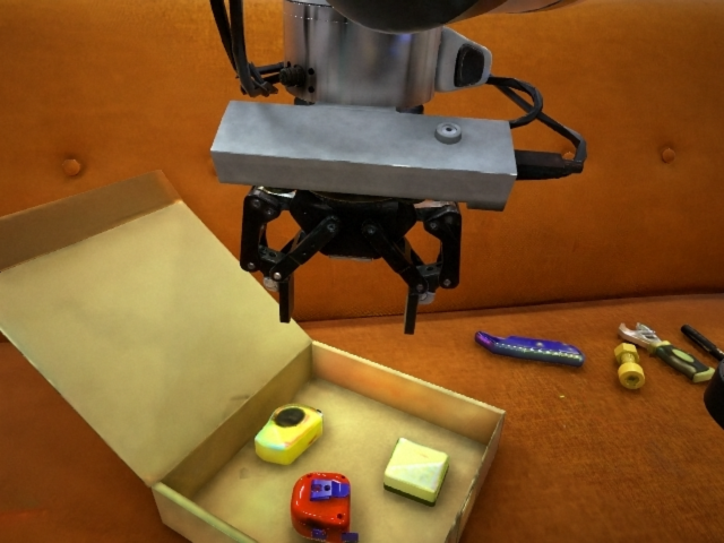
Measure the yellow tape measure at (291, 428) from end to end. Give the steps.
Actual span ≈ 7.4 cm
Endpoints: (261, 459), (313, 407)
Apparent span = √((313 − 261)² + (459 − 407)²) = 74 px
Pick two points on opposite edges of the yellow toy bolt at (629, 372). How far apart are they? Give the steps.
Actual span ≈ 4.9 cm
Endpoints: (624, 354), (635, 389)
Apparent span = √((635 − 624)² + (389 − 354)²) = 37 px
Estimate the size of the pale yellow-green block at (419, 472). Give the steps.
Actual span ≈ 5.5 cm
Endpoints: (389, 461), (443, 481)
Apparent span = √((443 − 389)² + (481 − 461)²) = 58 px
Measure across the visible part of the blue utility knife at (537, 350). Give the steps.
Actual span ≈ 14.1 cm
Endpoints: (475, 341), (584, 357)
Apparent span = √((584 − 475)² + (357 − 341)²) = 110 px
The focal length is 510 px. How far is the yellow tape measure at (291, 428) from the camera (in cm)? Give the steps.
Depth = focal length × actual span ÷ apparent span = 510 × 7.4 ÷ 74 = 51.0 cm
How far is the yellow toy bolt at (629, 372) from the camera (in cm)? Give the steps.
Depth = focal length × actual span ÷ apparent span = 510 × 4.9 ÷ 37 = 67.5 cm
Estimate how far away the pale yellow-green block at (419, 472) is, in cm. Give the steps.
Depth = focal length × actual span ÷ apparent span = 510 × 5.5 ÷ 58 = 48.4 cm
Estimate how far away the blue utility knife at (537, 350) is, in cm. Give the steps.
Depth = focal length × actual span ÷ apparent span = 510 × 14.1 ÷ 110 = 65.4 cm
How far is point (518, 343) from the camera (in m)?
0.682
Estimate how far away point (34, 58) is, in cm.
66.7
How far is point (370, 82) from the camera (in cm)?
25.4
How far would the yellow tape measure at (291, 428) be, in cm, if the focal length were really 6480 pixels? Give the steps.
Depth = focal length × actual span ÷ apparent span = 6480 × 7.4 ÷ 74 = 648.0 cm
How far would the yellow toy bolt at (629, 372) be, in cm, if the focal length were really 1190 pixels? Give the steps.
Depth = focal length × actual span ÷ apparent span = 1190 × 4.9 ÷ 37 = 157.6 cm
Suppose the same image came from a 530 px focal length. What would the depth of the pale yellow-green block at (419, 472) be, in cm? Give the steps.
Depth = focal length × actual span ÷ apparent span = 530 × 5.5 ÷ 58 = 50.3 cm
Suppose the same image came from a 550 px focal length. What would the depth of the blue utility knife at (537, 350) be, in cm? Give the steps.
Depth = focal length × actual span ÷ apparent span = 550 × 14.1 ÷ 110 = 70.5 cm
